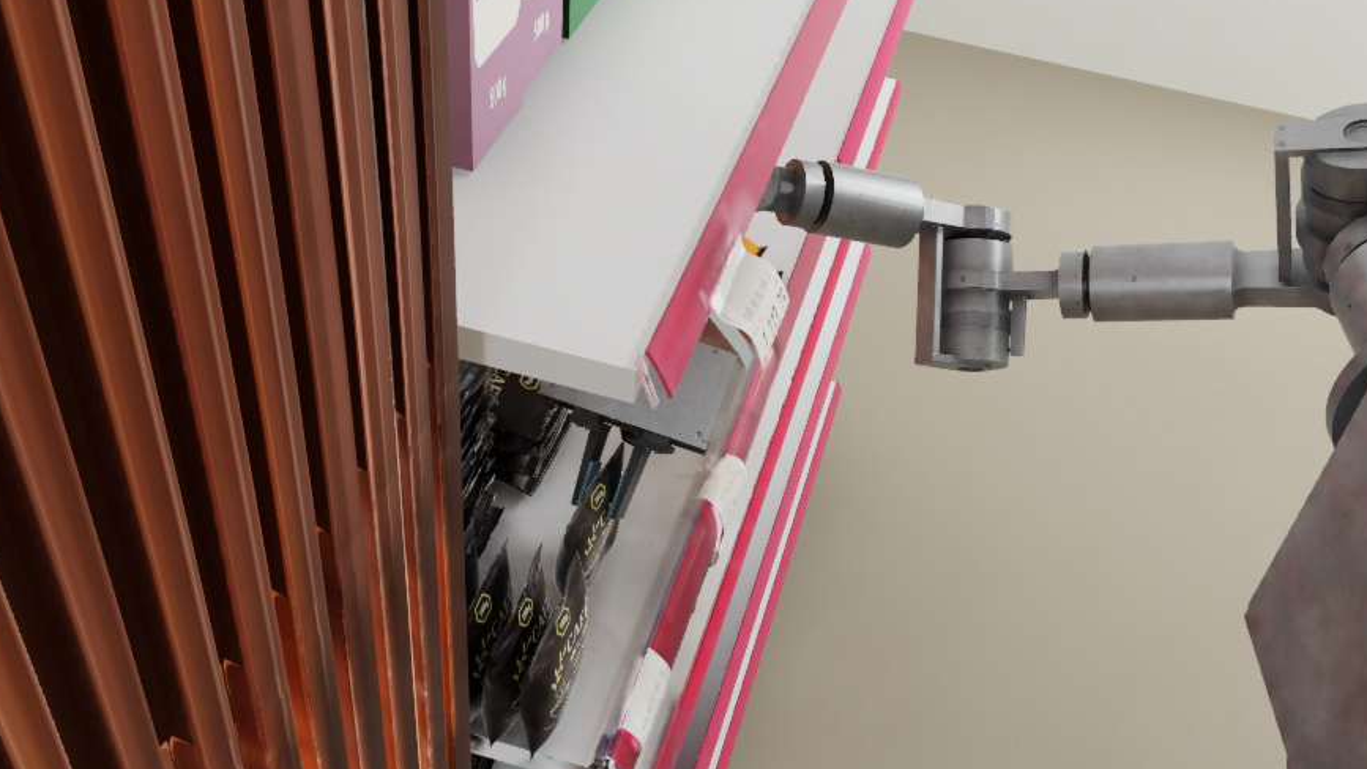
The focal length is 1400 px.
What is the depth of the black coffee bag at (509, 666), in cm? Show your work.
Physical span: about 13.5 cm
Opposite edges: (487, 735), (542, 566)
Span in the image = sqrt((542 - 487)^2 + (735 - 566)^2) = 178 px
Distance = focal length * physical span / span in the image = 1400 * 13.5 / 178 = 106.2 cm
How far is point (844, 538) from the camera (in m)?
3.028
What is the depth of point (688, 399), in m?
1.147
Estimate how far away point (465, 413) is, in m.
1.109
